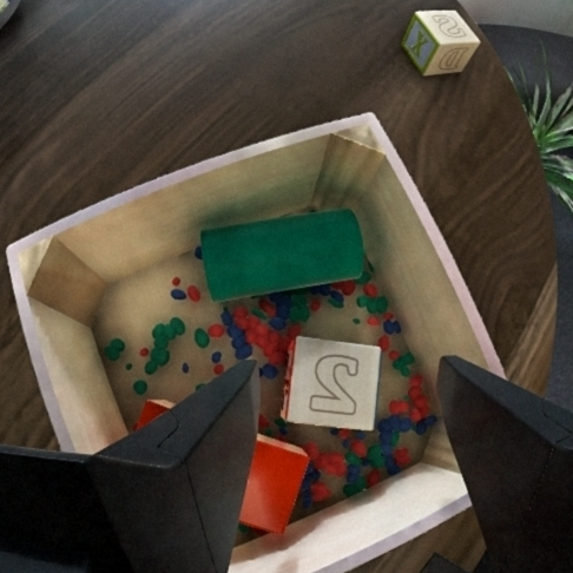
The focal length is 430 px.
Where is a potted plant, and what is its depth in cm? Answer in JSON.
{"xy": [560, 160], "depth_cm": 80.0}
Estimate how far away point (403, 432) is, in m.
0.174
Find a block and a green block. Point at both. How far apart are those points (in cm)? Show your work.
Block: at (335, 379), depth ≈ 14.7 cm
Green block: at (290, 259), depth ≈ 15.4 cm
Offset across the image ≈ 4.5 cm
Depth offset = 15.4 − 14.7 = 0.7 cm
Distance = √(offset across the image² + depth offset²) = √(4.5² + 0.7²) = 4.6 cm
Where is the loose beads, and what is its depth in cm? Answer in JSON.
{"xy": [387, 461], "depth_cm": 17.1}
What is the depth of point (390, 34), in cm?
22.0
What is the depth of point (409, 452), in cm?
17.6
